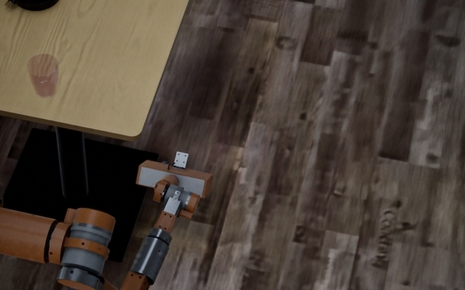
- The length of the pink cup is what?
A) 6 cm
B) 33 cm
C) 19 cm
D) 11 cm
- D)
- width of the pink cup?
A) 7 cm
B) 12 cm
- A)
